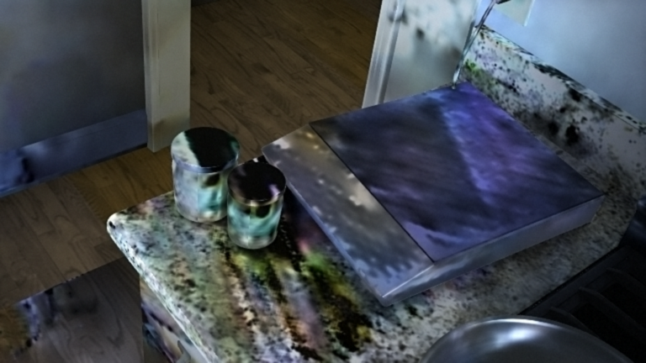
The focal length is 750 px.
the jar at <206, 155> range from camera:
88.7 cm
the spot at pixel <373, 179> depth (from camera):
95.1 cm
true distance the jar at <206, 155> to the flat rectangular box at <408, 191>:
25.5 cm
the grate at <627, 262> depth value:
95.0 cm
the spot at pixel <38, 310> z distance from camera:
192.6 cm
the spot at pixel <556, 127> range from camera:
114.5 cm
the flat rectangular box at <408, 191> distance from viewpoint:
94.2 cm
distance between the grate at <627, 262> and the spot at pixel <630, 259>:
0.8 cm
